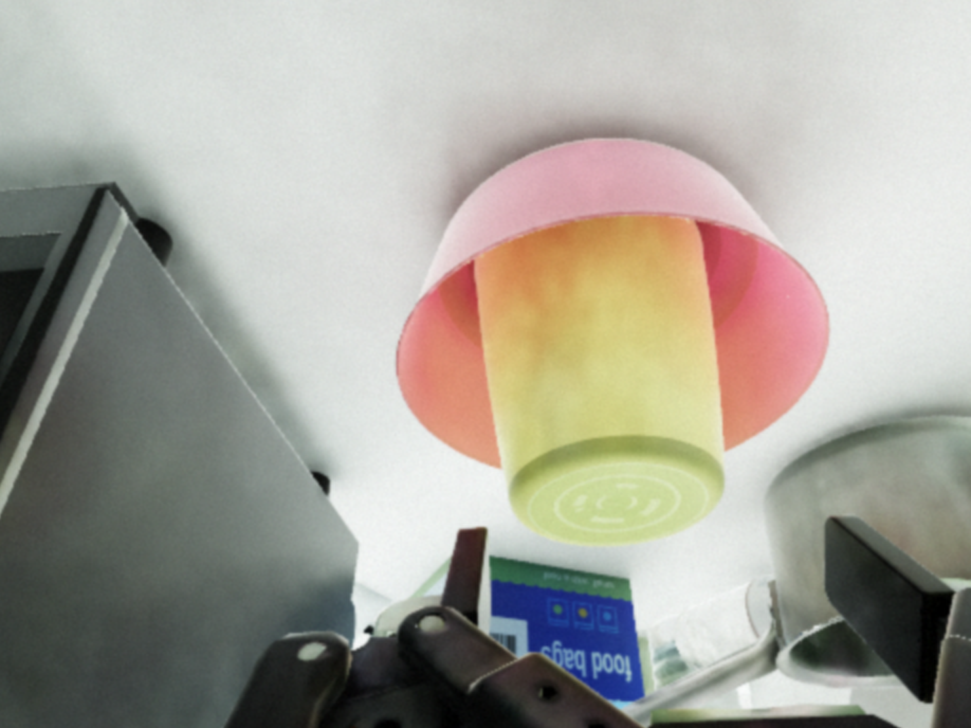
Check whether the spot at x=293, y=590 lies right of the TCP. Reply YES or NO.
NO
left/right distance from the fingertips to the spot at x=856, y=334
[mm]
98 mm to the right
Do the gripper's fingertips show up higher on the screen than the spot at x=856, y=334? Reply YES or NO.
NO
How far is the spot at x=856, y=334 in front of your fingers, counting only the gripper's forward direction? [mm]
About 84 mm
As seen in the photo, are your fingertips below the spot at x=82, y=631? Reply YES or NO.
NO
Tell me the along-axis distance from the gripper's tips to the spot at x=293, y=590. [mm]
About 75 mm
